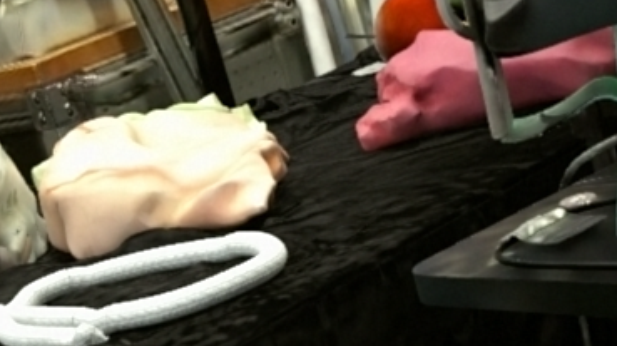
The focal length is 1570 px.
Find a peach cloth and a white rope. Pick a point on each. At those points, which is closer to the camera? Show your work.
Peach cloth: at (169, 156), depth ≈ 118.2 cm
White rope: at (34, 326), depth ≈ 99.4 cm
Comparison: 99.4 < 118.2
Closer: white rope
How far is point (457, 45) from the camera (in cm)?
120.2
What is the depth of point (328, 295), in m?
0.89
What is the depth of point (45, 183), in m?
1.20
